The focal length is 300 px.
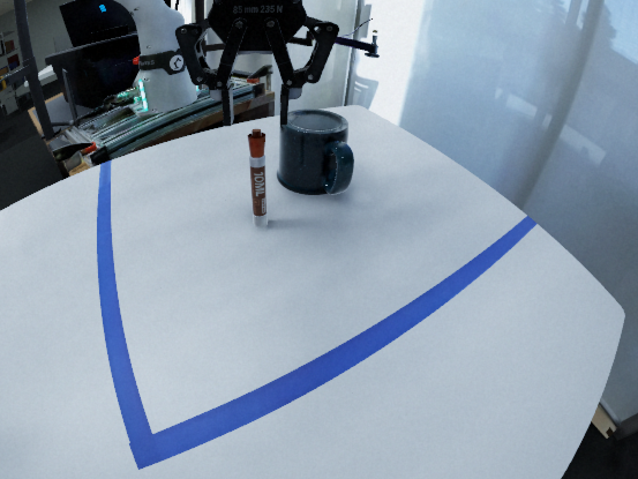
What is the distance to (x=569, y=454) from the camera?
0.531 ft

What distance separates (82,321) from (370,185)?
16.70 inches

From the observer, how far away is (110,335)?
9.04 inches

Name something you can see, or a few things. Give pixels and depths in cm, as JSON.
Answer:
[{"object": "marker", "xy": [260, 219], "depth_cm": 34.3}, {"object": "mug", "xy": [324, 139], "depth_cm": 35.3}]

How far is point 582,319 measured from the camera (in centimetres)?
28.3

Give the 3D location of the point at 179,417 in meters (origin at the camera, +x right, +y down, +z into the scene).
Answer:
(-0.114, 0.143, 0.190)

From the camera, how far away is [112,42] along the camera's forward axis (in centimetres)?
51.1

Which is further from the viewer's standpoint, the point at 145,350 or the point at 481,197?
the point at 481,197

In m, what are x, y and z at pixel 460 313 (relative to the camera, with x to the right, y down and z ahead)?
(0.153, 0.079, 0.287)

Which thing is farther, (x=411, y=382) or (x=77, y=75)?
(x=77, y=75)

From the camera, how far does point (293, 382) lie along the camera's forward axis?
0.740 feet

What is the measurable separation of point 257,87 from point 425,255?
66.3 cm

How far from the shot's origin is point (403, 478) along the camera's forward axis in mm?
170

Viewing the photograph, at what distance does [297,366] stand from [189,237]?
0.661 feet

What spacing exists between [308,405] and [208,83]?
0.952 ft

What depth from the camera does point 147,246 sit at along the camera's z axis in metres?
0.316

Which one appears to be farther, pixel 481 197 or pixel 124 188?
pixel 481 197

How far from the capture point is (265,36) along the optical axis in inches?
8.02
